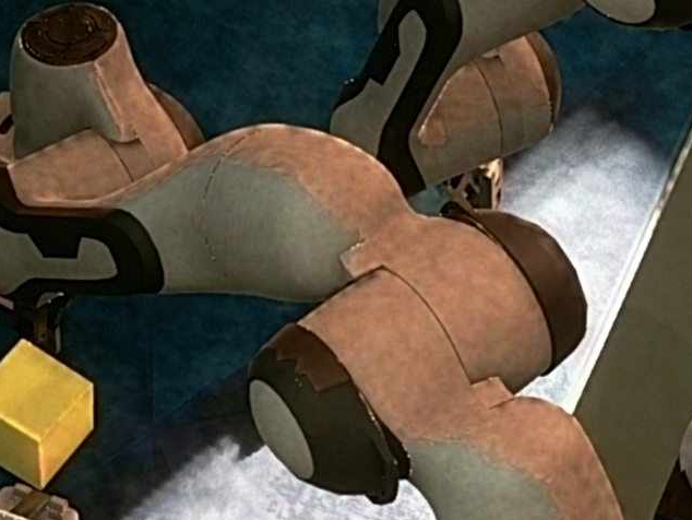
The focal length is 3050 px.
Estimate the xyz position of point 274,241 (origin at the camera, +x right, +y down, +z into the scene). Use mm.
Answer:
(-43, -11, 1847)

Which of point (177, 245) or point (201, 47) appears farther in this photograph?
point (201, 47)

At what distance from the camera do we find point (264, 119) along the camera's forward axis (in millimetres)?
2687

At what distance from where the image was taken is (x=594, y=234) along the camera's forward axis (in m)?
2.632

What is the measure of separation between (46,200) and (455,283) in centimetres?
37.5

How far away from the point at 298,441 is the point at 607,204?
910 mm

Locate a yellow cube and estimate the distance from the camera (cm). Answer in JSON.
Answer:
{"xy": [47, 412], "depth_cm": 241.6}

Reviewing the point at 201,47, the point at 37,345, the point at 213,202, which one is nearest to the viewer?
the point at 213,202

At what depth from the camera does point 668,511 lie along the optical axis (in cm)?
244.8

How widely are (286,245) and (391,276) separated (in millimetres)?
68

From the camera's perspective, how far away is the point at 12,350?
244.9cm

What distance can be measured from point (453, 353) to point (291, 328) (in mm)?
98

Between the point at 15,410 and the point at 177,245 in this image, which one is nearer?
the point at 177,245

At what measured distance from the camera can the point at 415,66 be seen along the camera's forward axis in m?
2.210

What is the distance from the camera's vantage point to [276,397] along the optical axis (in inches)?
70.60

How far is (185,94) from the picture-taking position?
2.698 m

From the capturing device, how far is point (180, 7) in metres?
2.756

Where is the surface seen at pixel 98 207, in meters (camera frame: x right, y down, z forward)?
(-0.161, -0.035, 1.999)
